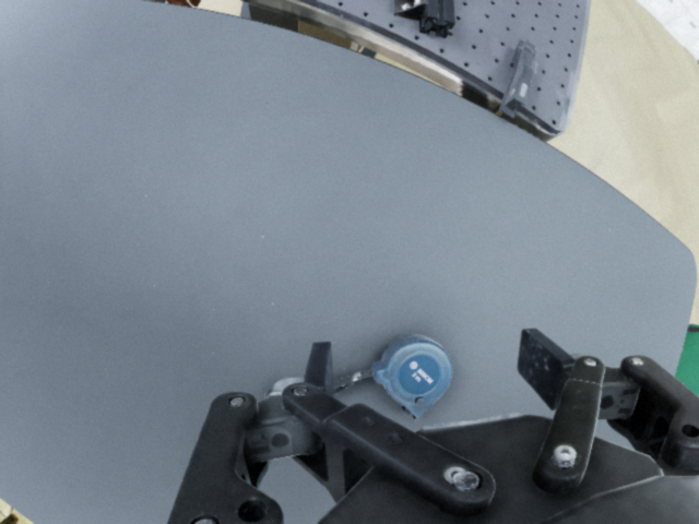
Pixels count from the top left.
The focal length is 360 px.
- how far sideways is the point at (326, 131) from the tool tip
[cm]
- left by 5.5 cm
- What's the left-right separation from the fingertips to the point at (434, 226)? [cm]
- right by 4.5 cm
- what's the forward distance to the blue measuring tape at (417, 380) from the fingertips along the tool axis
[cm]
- 10.9 cm
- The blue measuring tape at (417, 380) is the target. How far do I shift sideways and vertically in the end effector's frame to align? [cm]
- right by 2.3 cm, down by 8.4 cm
